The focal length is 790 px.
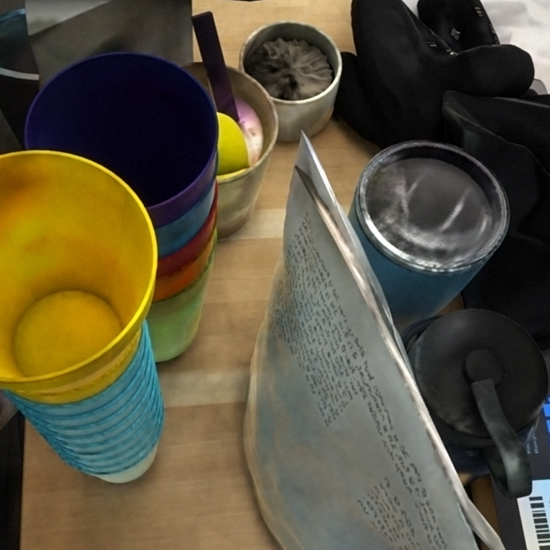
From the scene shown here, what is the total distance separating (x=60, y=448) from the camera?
409mm

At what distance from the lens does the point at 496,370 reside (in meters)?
0.381

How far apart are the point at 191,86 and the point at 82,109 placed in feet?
0.199

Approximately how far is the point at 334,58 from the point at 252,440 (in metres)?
0.324

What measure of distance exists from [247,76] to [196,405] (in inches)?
9.40

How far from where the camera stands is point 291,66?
654 millimetres

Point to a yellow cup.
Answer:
(50,256)

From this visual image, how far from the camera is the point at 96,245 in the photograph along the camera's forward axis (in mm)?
326

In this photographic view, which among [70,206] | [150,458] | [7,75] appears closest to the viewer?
[70,206]

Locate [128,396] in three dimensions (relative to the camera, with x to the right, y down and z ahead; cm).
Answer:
(-6.5, 5.4, 35.3)

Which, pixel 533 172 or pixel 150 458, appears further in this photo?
pixel 533 172

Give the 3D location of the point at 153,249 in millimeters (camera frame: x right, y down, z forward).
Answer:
(-42, -9, 275)

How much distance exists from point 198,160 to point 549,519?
12.41 inches

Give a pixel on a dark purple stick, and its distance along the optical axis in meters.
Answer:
[219, 85], 0.546 meters

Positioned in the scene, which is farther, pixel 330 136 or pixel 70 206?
pixel 330 136

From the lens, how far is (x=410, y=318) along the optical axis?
51.0cm

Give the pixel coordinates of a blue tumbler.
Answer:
[409,285]

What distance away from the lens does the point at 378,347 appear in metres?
0.329

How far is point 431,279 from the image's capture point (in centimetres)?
44.7

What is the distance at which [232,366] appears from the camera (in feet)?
1.935
